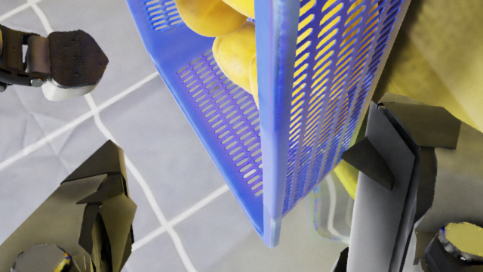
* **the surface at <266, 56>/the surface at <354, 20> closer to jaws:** The surface at <266, 56>.
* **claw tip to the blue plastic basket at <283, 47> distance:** 38 mm.
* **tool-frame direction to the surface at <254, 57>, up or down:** Down.
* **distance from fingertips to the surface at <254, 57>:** 223 mm.
